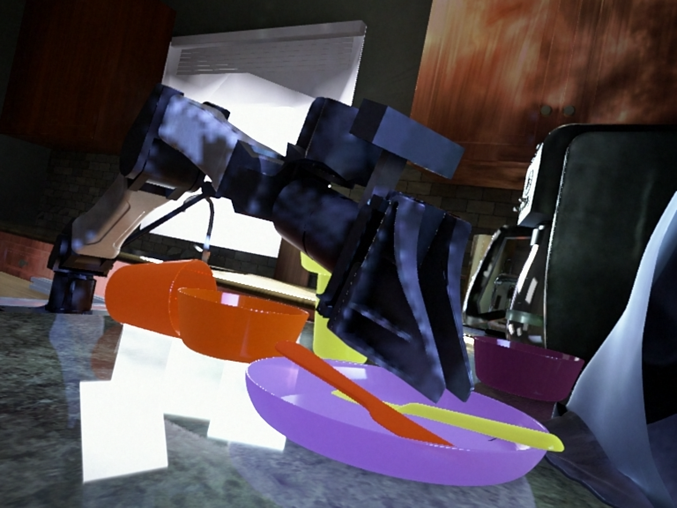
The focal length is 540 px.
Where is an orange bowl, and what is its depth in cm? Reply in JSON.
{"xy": [256, 324], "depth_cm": 44.1}
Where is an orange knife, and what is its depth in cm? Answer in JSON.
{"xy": [406, 430], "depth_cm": 30.9}
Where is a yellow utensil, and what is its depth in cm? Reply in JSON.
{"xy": [537, 437], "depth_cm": 27.2}
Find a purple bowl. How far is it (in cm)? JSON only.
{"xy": [499, 354], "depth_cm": 56.9}
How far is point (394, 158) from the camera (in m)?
0.391
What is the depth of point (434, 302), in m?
0.369
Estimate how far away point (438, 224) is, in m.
0.379
